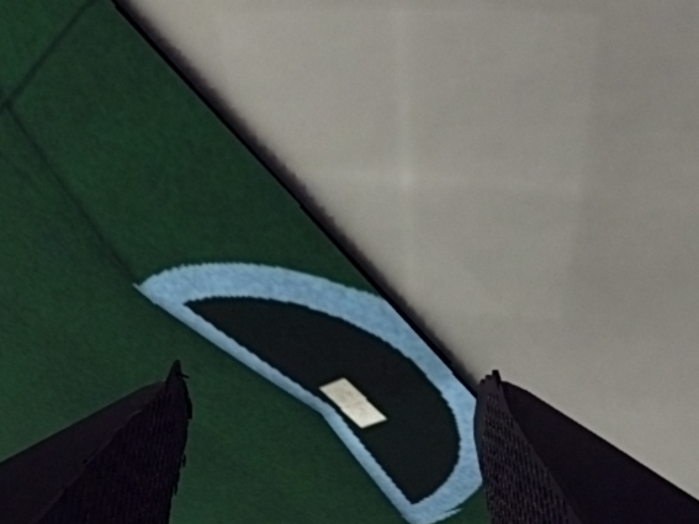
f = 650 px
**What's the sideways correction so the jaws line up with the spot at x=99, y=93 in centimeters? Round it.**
left by 7

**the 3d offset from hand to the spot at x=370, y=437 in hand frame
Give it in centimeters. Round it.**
right by 1, down by 11, forward by 12

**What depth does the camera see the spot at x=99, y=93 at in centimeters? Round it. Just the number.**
18

